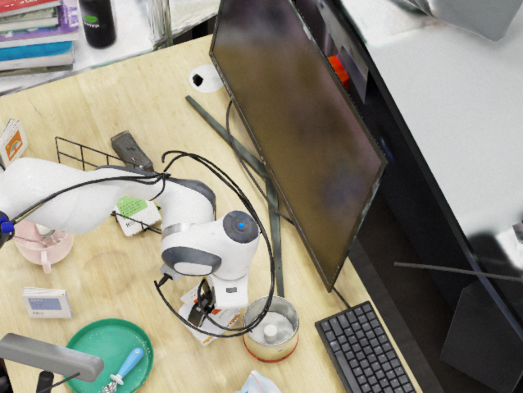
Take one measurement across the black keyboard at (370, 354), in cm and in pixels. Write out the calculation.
Physical size: about 12.7 cm
Edges: (336, 372), (391, 344)
Apparent size = sqrt((391 - 336)^2 + (372 - 344)^2) = 62 px
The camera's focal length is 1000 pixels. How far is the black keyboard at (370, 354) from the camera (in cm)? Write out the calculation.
Depth = focal length * physical size / apparent size = 1000 * 12.7 / 62 = 204.8 cm
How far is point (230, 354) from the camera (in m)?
2.098
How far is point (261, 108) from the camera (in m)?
2.274
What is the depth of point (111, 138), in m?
2.384
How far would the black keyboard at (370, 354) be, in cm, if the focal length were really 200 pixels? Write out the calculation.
Depth = focal length * physical size / apparent size = 200 * 12.7 / 62 = 41.0 cm
